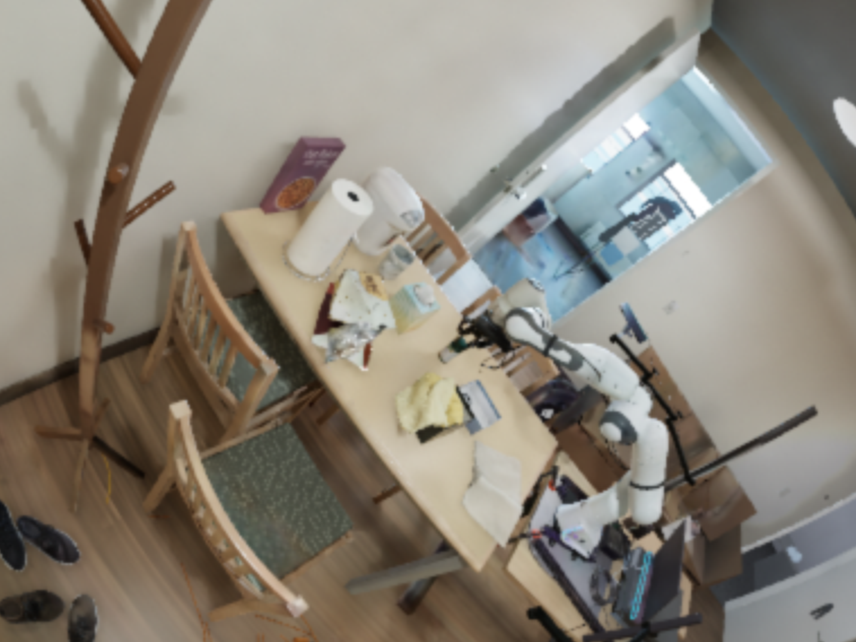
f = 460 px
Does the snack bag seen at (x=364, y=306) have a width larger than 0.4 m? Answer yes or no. No
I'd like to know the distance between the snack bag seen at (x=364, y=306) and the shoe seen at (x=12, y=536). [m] Approx. 1.38 m
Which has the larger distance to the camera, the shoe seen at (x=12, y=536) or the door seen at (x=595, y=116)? The door
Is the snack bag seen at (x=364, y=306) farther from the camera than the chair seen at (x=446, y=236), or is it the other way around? The chair
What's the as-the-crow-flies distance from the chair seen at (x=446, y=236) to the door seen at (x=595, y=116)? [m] Approx. 1.14 m
